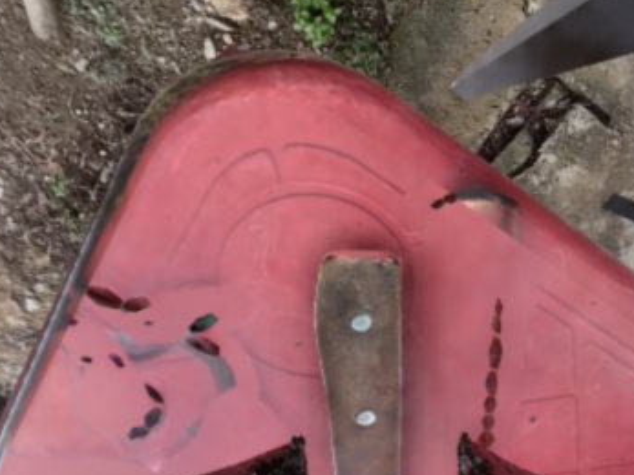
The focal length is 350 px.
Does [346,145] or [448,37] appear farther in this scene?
[448,37]

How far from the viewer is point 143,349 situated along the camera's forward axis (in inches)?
5.80

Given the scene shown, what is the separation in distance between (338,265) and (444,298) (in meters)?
0.041

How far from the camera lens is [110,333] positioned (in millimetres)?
148

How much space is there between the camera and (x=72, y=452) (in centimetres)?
17.3

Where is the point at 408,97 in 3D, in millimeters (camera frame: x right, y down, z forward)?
(218, -307, 713)

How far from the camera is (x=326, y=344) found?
0.362 ft

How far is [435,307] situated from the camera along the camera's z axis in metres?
0.113

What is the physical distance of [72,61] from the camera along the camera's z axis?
0.890 meters

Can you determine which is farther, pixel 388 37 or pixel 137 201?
pixel 388 37

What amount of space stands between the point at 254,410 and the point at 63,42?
986 millimetres

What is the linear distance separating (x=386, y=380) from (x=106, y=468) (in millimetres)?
126

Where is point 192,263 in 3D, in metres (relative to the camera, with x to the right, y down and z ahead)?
(-0.034, 0.008, 0.130)

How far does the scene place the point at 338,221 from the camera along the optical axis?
0.368ft

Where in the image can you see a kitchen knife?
(362, 399)

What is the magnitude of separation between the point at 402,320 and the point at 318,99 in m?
0.077

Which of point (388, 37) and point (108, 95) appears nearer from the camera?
point (388, 37)

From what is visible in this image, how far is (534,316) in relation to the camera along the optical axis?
10.5 centimetres
